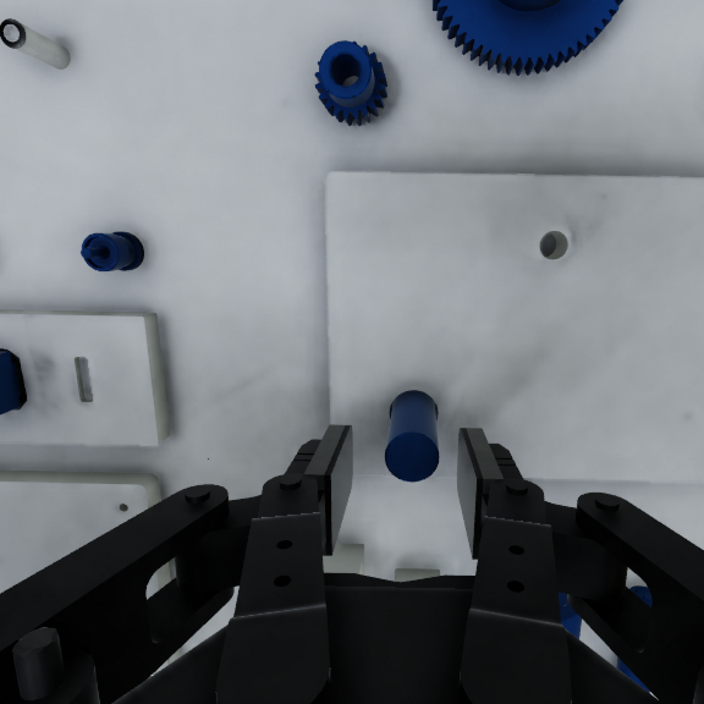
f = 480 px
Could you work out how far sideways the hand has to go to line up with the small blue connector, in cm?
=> 9.5 left
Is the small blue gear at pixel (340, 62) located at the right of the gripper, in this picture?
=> nope
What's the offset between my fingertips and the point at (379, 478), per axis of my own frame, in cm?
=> 1.1 left; 2.5 down; 3.9 forward
